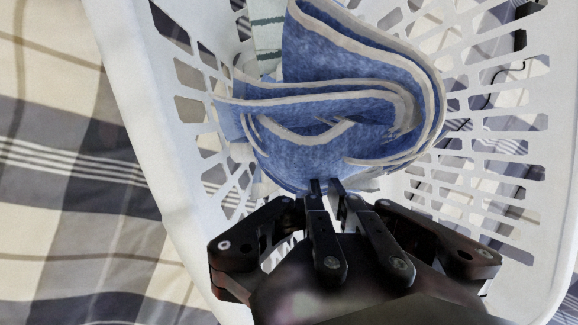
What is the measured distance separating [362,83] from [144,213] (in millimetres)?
407

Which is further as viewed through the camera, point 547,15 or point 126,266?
point 126,266

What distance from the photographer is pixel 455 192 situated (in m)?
0.50

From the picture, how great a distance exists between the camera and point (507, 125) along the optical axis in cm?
49.9

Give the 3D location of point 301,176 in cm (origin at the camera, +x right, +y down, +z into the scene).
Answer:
(1.1, 1.2, 16.1)

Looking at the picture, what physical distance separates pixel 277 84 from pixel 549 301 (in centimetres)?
45.5

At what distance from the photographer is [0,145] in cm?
27.7

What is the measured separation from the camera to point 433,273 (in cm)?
7.6

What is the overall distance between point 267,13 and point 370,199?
1.380 feet

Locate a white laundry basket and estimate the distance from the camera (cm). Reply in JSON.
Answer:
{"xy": [571, 152], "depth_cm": 21.0}

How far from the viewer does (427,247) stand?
10.5 cm

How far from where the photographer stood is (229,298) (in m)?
0.09

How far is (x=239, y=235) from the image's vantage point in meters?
0.09

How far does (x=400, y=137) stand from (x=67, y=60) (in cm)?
42.7

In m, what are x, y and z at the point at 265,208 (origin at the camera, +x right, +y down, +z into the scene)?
(-0.013, 0.027, 0.111)

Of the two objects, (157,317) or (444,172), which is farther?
(444,172)

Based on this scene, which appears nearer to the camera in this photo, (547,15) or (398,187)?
(547,15)

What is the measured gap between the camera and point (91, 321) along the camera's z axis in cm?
35.8
